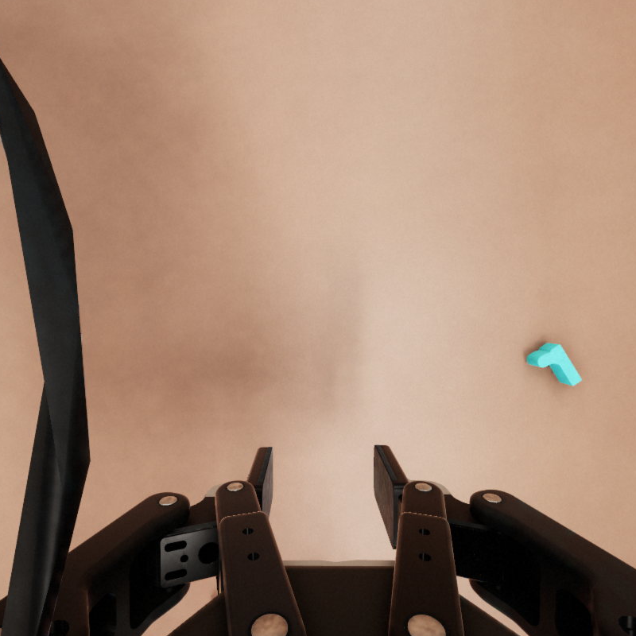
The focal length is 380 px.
the teal small letter @ (569, 376) depth value: 222 mm
shallower of the spot at pixel (503, 627) and the spot at pixel (79, 225): the spot at pixel (503, 627)
camera-to-spot at pixel (533, 182) distance: 230 mm
distance from camera to the spot at pixel (627, 161): 233 mm
